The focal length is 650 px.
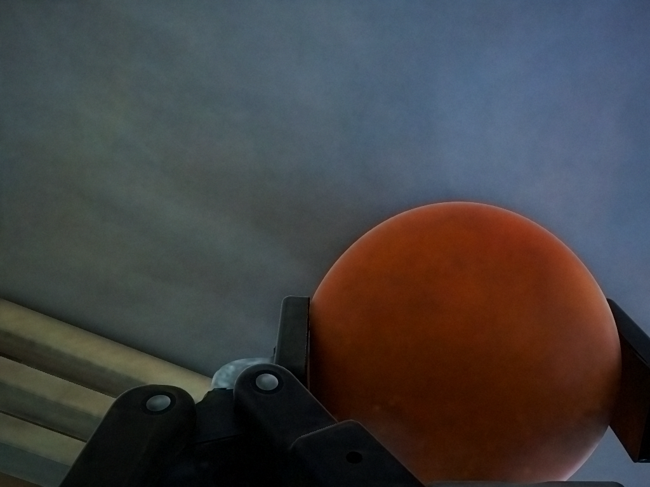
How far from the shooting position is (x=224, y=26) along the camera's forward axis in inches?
6.75

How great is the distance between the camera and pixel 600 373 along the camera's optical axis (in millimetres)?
126

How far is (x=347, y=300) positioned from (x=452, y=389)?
2.8 centimetres

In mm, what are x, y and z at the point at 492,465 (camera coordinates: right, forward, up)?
(32, 123, -42)

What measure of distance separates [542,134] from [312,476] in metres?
0.127

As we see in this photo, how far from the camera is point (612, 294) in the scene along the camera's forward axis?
200mm

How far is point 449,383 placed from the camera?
12.1 cm

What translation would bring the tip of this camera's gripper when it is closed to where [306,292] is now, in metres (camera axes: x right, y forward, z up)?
(-0.036, 0.026, 0.008)

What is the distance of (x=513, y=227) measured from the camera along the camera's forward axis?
0.135 m

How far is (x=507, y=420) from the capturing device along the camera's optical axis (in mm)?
120

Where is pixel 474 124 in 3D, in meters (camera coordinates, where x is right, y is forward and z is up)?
(0.042, 0.181, 0.033)

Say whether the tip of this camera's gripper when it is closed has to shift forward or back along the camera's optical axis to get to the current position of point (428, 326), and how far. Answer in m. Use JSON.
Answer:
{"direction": "back", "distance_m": 0.049}

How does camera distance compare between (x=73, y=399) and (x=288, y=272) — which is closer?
(x=73, y=399)

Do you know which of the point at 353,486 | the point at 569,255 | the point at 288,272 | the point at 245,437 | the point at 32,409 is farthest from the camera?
the point at 288,272

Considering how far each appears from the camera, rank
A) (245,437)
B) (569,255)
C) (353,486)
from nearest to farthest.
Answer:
(353,486), (245,437), (569,255)

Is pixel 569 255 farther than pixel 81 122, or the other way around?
pixel 81 122

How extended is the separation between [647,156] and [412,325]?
0.104 meters

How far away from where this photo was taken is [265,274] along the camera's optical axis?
19.6cm

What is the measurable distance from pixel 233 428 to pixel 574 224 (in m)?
0.124

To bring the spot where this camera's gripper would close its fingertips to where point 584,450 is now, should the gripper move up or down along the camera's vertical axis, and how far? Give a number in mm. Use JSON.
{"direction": "down", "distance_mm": 19}

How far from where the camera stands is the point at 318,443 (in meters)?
0.095

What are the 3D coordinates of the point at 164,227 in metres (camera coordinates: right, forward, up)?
(-0.047, 0.191, 0.005)

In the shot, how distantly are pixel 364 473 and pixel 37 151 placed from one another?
0.139m

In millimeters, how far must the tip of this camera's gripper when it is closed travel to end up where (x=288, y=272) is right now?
50

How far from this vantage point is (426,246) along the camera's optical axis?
132 millimetres

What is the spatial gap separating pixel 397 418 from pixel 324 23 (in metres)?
0.104

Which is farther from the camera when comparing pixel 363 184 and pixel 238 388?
pixel 363 184
